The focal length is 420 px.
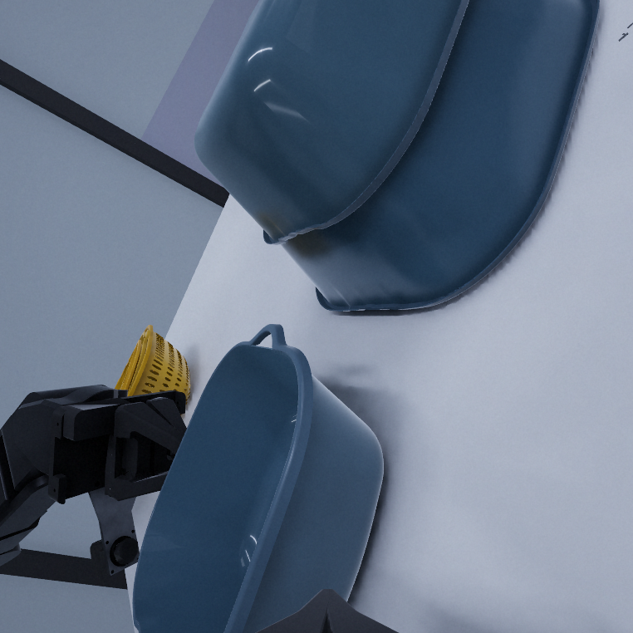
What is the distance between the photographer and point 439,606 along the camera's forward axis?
0.495 feet

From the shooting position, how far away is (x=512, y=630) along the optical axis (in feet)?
0.418

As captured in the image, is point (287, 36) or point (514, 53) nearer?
point (287, 36)

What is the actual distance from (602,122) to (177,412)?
1.020ft

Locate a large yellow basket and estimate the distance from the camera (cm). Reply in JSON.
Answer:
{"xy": [153, 345], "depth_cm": 56.6}

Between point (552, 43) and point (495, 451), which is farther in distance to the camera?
point (552, 43)

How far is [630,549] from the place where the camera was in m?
0.111

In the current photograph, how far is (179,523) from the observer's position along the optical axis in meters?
0.263

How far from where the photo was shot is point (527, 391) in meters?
0.155

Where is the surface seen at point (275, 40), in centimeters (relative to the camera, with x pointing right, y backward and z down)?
(-1.6, -17.0, -11.1)

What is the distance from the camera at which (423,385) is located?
0.203 metres

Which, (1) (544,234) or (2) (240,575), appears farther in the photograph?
(2) (240,575)

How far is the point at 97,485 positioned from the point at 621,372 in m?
0.342

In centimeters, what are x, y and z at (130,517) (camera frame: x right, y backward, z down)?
(-15.1, -35.0, 16.3)

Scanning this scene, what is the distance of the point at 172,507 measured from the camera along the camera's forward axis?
26.5 cm

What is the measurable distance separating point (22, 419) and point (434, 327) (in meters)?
0.343

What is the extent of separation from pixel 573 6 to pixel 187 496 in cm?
34.2

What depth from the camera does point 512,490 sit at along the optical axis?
145 millimetres
